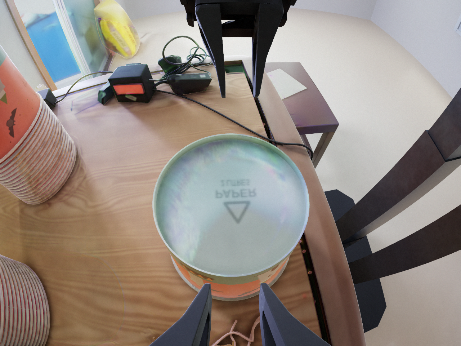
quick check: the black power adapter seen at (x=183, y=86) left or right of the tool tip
left
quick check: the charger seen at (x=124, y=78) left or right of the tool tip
left
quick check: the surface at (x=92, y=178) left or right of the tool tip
left
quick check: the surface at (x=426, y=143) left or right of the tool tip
right
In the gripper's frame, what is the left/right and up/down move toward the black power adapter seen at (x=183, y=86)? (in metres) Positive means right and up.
-0.097, 0.116
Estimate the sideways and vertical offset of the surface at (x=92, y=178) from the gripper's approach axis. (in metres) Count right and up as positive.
-0.238, -0.027
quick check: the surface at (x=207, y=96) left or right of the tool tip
left
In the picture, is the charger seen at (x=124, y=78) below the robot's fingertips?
no
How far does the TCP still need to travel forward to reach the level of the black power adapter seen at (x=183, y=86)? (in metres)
0.385
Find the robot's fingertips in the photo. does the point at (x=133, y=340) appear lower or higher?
lower
